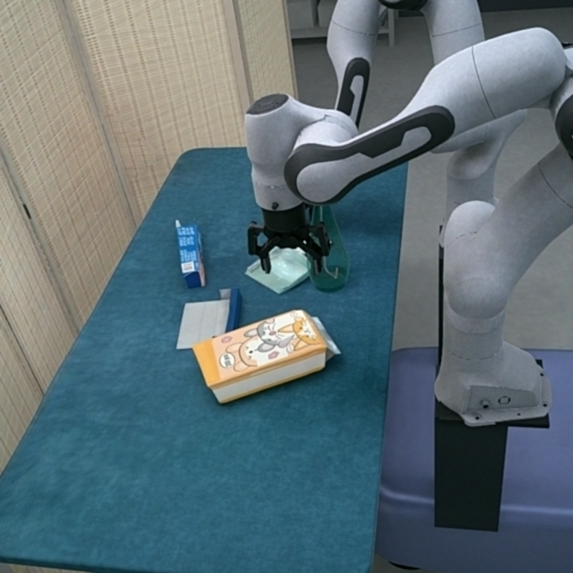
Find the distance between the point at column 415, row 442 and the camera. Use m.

roughly 1.90 meters

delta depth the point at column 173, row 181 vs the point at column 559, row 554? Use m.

roughly 0.52 meters

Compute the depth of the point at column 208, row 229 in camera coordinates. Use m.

roughly 2.06 meters

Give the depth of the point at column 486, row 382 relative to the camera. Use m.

roughly 1.40 meters

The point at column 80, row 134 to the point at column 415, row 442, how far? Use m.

roughly 1.32 meters

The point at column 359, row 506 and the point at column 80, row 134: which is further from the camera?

the point at column 80, row 134

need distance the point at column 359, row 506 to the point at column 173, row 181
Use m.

roughly 1.27 meters

